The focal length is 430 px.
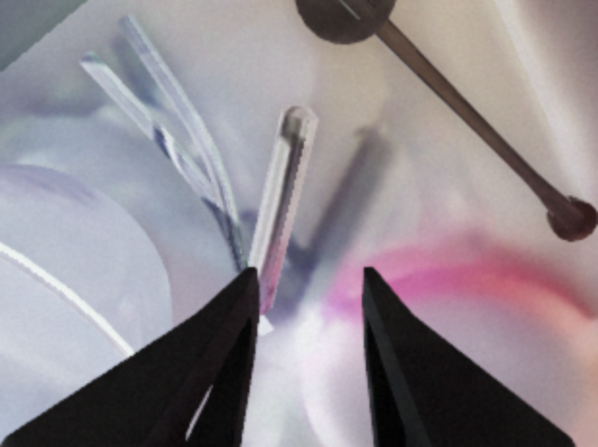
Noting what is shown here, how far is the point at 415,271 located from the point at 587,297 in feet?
0.341

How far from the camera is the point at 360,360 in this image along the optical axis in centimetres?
29.7

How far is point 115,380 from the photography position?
0.240 feet

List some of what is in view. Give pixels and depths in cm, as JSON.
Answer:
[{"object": "dark brown spoon", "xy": [343, 10], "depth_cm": 20.6}, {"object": "metal whisk", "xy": [302, 119], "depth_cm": 21.6}]

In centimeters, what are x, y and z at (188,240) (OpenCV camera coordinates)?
(-6.8, 1.0, 27.9)

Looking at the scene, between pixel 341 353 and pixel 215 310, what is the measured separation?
8.46 inches

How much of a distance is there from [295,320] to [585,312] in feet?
0.594

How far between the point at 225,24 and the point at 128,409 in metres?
0.204

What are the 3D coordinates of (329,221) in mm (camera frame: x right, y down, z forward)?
(19, -2, 259)

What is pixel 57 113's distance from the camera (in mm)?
258

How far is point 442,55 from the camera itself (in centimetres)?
21.2

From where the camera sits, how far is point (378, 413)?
0.352ft

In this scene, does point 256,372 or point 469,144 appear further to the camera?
point 256,372

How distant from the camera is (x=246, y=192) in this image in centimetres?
26.0

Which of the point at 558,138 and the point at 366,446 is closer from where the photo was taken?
the point at 558,138

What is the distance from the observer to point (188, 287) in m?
0.294

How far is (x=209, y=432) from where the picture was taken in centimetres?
10.8

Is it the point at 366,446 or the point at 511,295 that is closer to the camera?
the point at 511,295
